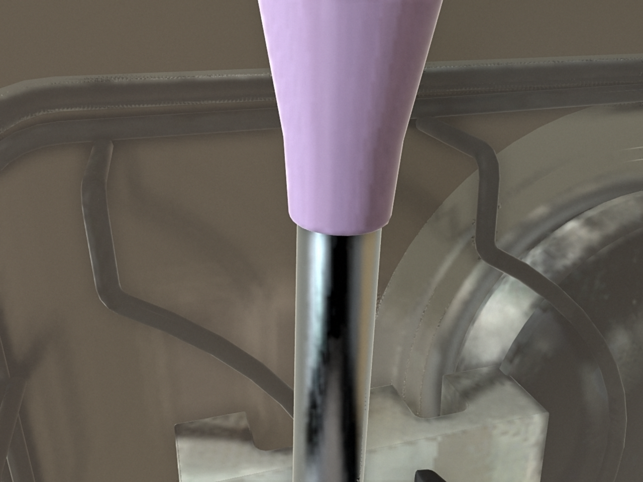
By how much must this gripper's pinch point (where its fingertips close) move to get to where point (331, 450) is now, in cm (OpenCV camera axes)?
(0.5, -1.2, -0.5)

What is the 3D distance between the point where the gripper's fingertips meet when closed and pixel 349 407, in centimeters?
2.3

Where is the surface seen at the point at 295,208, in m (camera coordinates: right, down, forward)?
(-0.004, -0.005, 0.089)

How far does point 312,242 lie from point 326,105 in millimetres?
21

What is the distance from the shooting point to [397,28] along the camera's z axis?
74 mm

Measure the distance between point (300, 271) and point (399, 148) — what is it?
0.080 ft

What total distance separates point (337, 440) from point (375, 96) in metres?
0.06

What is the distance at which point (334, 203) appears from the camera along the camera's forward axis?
0.277ft

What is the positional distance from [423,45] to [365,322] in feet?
0.14

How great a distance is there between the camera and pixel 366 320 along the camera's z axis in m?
0.10

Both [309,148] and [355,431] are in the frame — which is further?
[355,431]

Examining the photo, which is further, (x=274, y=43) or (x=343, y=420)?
(x=343, y=420)

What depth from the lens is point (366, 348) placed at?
98mm

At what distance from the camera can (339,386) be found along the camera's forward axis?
0.10m

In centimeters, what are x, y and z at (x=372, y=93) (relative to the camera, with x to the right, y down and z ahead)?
(0.7, -1.9, 7.7)

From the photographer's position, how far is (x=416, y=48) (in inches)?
3.05

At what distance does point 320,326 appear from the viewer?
0.309 ft

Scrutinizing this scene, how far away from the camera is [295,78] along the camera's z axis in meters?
0.08

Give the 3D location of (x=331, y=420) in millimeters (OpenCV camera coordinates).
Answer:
(2, 30, 100)

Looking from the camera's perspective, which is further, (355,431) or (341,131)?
(355,431)

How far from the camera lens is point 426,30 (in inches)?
3.05
